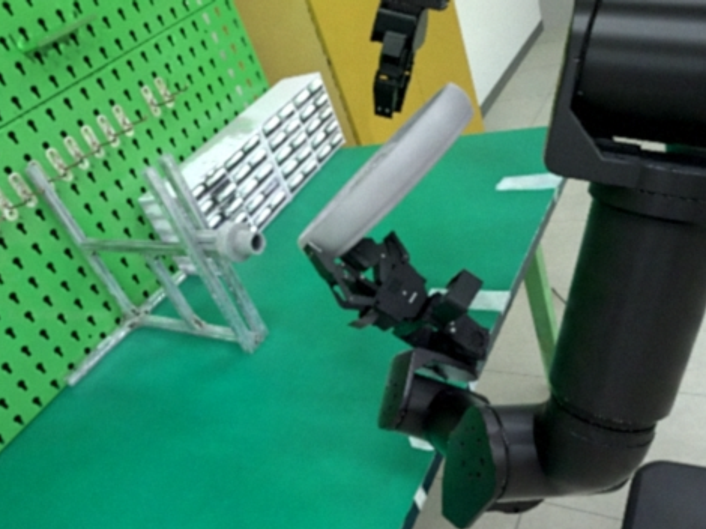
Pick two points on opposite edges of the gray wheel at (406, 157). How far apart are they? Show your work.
True span ≈ 25.2 cm
Endpoints: (318, 246), (468, 96)
Span in pixels = sqrt((468 - 318)^2 + (246 - 96)^2) = 212 px
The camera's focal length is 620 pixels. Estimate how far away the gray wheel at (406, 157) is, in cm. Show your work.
Depth = focal length * true span / span in pixels = 620 * 25.2 / 212 = 73.7 cm
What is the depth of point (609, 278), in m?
0.388
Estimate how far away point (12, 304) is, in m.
1.249
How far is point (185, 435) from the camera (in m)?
1.084
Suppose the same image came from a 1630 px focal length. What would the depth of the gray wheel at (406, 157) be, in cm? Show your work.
Depth = focal length * true span / span in pixels = 1630 * 25.2 / 212 = 193.8 cm
